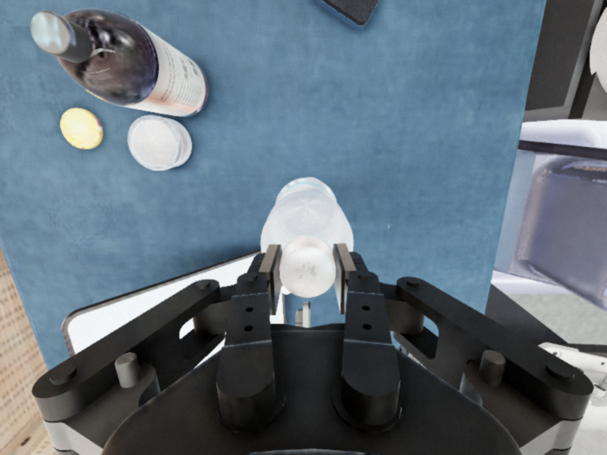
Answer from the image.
### The clear water bottle at (298, 204) closer than 10 cm to the lens? Answer yes or no.
no

### From where this photo was taken, how far away is the yellow round lid at (85, 129)?
35 cm

### Give the depth of the small clear jar at (187, 142) relative to the camera.
35 cm

